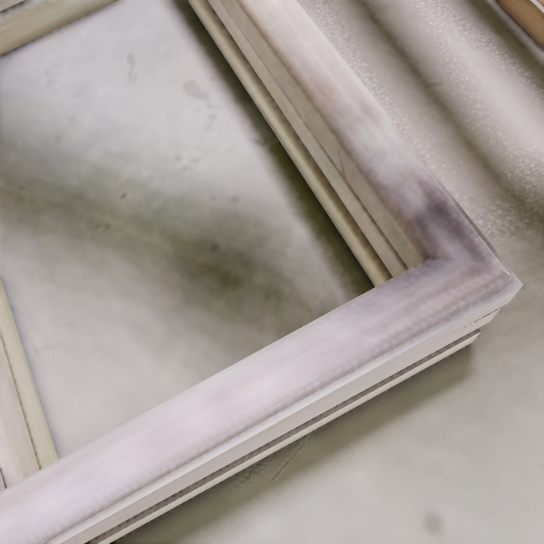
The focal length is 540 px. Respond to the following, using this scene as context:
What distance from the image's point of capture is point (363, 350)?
254 mm

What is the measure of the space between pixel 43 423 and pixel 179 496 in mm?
116

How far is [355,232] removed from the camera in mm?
371

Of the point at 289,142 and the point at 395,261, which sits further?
the point at 289,142

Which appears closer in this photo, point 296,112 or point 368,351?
point 368,351

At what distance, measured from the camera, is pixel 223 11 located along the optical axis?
0.43 metres

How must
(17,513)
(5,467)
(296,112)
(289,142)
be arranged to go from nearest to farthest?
(17,513), (5,467), (296,112), (289,142)

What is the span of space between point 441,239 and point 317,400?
10.0 centimetres

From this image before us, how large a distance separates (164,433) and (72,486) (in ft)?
0.15

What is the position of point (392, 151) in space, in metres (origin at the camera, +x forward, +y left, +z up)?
(0.290, -0.065, 0.064)

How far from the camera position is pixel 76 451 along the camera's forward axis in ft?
0.84

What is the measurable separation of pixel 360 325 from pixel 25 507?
6.78 inches

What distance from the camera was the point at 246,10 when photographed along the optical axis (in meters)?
0.35

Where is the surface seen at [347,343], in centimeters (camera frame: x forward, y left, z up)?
(25.4, -3.5, -3.4)

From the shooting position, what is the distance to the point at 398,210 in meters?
0.28

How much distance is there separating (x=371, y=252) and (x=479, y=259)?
106 millimetres

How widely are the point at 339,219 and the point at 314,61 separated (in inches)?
4.41

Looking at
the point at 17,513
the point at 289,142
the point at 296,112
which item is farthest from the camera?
the point at 289,142

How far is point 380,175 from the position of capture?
28.9 centimetres

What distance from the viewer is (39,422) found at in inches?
14.43

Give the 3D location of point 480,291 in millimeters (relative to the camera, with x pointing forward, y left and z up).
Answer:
(260, -100, -9)

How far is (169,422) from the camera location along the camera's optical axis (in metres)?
0.25

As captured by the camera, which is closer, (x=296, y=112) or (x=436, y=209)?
(x=436, y=209)
